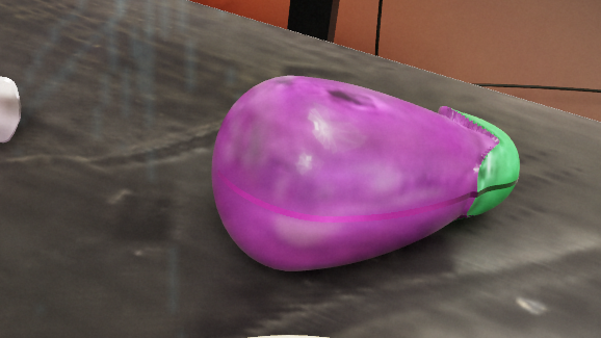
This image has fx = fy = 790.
how wide would u say the purple eggplant is
Reply in plain English. Something like 1.4 inches.
